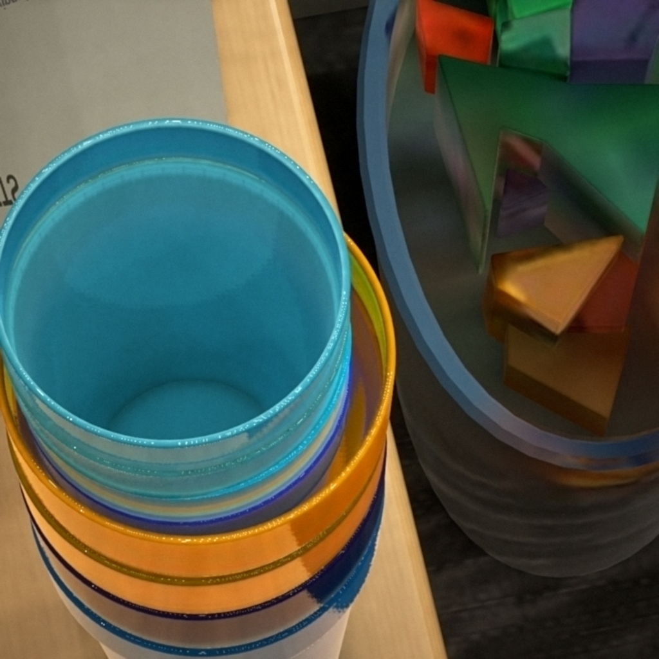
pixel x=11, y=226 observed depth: 0.54 m
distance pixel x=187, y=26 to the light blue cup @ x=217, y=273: 0.28 m
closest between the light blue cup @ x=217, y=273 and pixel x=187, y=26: the light blue cup @ x=217, y=273
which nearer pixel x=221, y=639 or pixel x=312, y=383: pixel x=312, y=383
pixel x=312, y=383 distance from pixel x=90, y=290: 0.09 m
